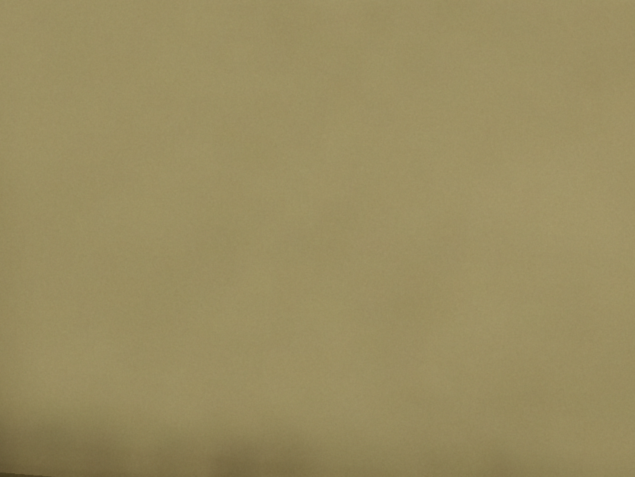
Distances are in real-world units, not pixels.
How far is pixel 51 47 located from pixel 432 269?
3.1 cm

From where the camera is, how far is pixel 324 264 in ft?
0.155

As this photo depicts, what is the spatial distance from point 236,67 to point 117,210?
1.3 centimetres

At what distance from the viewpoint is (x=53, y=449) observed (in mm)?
43

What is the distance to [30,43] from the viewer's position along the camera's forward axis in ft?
0.175

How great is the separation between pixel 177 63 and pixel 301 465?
29 millimetres

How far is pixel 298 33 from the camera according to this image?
5.4 centimetres

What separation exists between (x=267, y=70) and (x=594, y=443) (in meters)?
0.032

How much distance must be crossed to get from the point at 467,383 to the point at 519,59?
0.024m

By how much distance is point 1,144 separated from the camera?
0.050 meters

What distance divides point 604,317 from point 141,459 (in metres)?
0.029

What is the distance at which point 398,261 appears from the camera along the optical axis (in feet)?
0.155

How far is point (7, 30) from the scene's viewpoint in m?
0.054

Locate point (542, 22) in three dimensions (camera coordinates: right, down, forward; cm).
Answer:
(1.7, -1.6, 5.5)

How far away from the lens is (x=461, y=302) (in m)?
0.046

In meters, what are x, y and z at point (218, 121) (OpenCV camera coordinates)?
(-0.007, -0.008, 0.051)

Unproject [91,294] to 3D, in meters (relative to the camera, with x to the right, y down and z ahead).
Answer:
(-0.014, 0.004, 0.046)

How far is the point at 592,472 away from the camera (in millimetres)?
43
